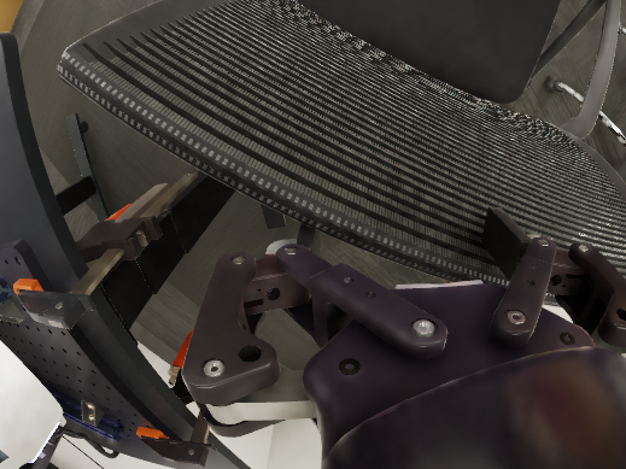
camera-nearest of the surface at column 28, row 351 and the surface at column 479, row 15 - the surface at column 28, row 351
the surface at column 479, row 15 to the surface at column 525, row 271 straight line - 56 centimetres
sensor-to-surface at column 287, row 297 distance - 12 centimetres
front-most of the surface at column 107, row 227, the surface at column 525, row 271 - the surface at column 525, row 271
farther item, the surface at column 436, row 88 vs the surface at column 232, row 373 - the surface at column 436, row 88
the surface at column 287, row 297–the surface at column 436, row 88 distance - 24 centimetres
